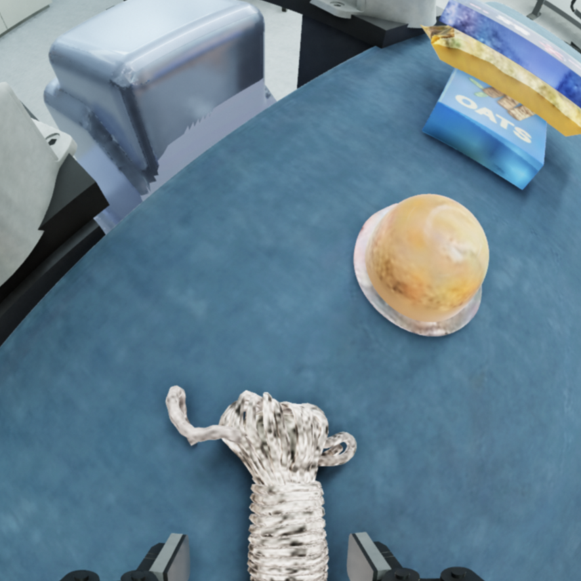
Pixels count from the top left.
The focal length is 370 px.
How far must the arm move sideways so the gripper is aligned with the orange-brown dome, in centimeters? 7.2 right
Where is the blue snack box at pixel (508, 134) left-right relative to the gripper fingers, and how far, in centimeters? 19.2 right
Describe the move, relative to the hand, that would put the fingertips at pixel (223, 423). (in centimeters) 2.0 left; 5.7 up; 1.8 forward
